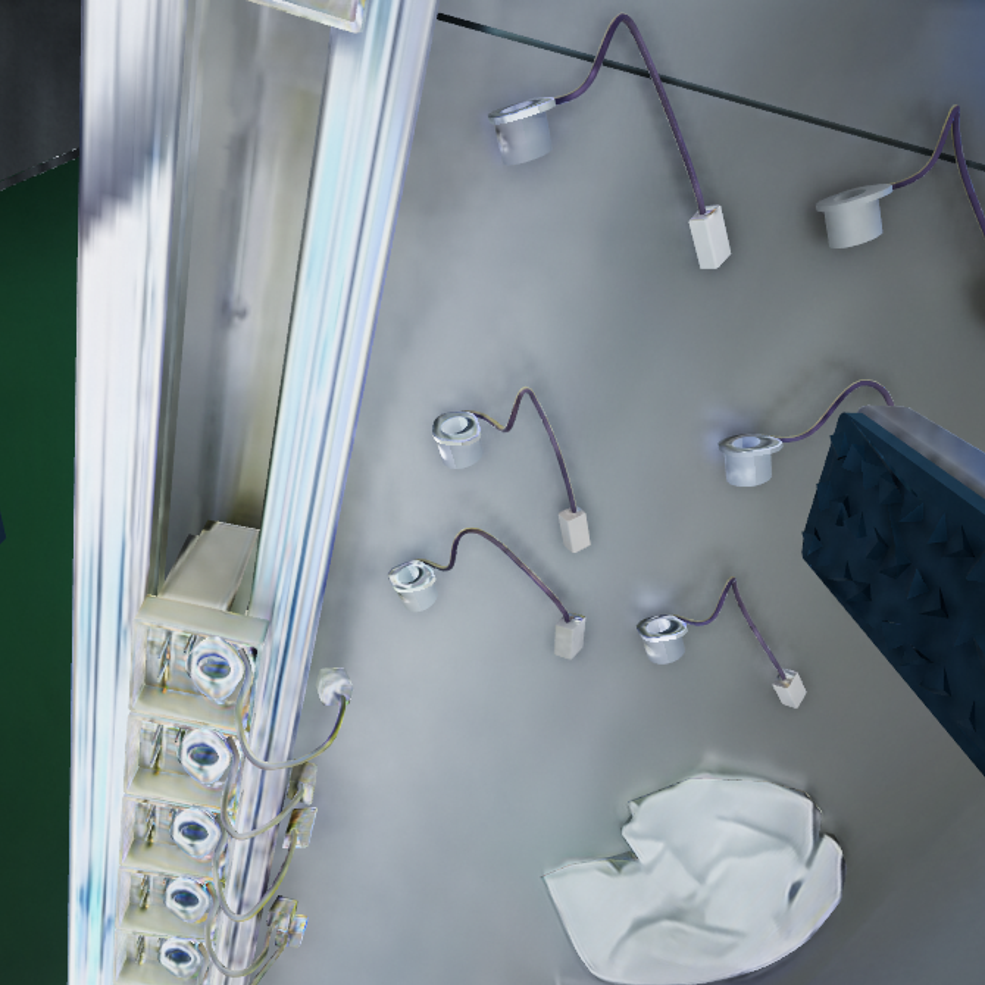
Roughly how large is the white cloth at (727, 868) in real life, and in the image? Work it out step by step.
Actual span ≈ 21.1 cm
Opposite edges: (573, 944), (820, 823)
Span in pixels = √((820 - 573)² + (944 - 823)²) = 275 px
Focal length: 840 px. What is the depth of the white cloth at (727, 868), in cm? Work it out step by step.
Depth = focal length · actual span / span in pixels = 840 · 21.1 / 275 = 64.5 cm
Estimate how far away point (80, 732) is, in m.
0.392
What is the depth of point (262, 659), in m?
0.359
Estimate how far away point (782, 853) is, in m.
0.594
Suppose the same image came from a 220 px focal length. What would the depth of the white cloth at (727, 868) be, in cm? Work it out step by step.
Depth = focal length · actual span / span in pixels = 220 · 21.1 / 275 = 16.9 cm
